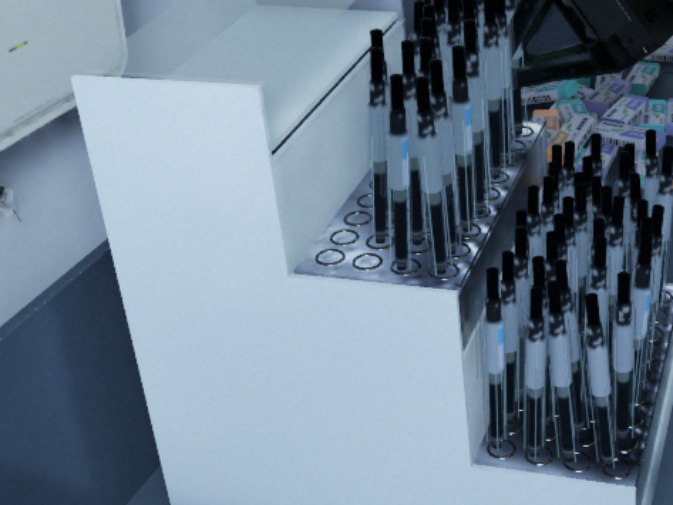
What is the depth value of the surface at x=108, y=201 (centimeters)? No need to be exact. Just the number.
57
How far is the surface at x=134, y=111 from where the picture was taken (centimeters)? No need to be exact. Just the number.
54
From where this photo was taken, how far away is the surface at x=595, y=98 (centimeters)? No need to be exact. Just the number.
103
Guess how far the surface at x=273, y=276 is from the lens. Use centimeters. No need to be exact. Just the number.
56
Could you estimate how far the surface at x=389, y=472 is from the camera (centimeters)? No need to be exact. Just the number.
60
